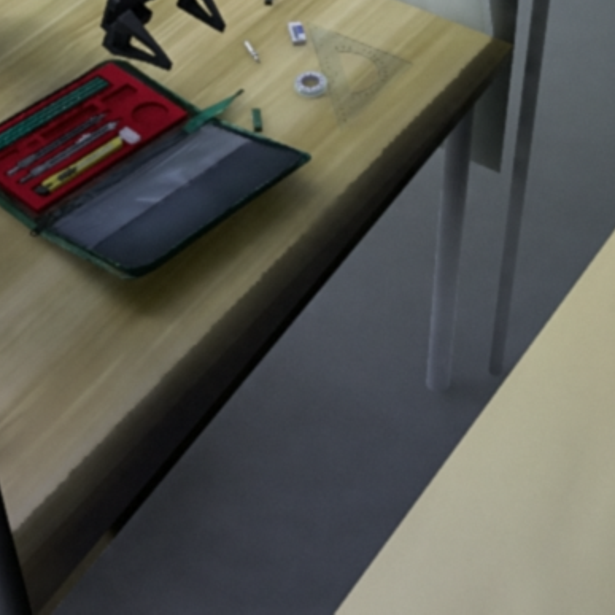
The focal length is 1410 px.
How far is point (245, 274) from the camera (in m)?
1.642
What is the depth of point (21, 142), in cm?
177.6
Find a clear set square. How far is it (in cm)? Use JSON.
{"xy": [340, 43], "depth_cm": 197.7}
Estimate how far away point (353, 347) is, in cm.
251.7
